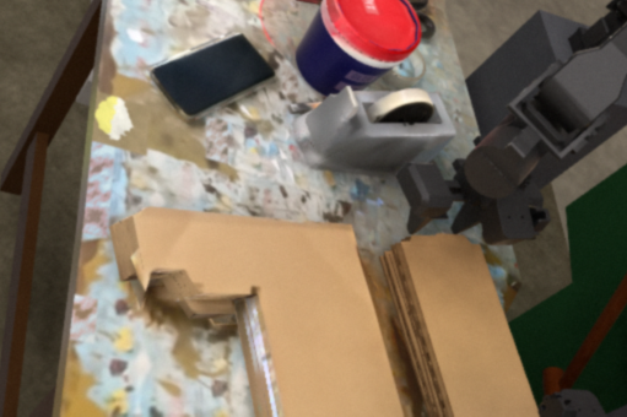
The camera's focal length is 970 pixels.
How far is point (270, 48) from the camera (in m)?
1.259
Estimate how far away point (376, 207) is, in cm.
118.8
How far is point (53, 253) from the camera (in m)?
1.766
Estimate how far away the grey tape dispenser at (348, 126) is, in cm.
126.5
